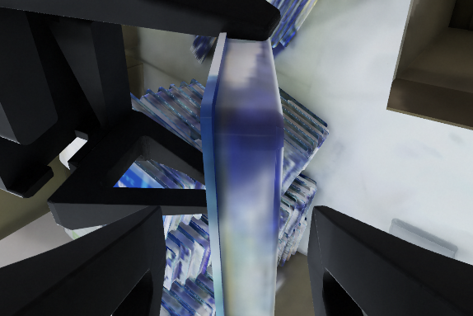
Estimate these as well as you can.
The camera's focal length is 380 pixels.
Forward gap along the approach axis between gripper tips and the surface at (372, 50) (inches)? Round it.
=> Approximately 14in.
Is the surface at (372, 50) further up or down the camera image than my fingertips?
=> In the camera image, the surface at (372, 50) appears further up.
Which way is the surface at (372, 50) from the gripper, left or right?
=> Right, no doubt.
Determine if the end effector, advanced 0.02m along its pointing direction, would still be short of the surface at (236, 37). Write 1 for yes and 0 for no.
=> 1
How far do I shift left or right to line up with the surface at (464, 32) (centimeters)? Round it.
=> 20cm right to line up with the surface at (464, 32).
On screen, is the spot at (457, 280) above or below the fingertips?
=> The spot at (457, 280) appears below the fingertips in the frame.
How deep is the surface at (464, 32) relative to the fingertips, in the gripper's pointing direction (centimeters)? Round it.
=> The surface at (464, 32): 29cm.
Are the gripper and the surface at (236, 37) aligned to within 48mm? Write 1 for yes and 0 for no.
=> 1
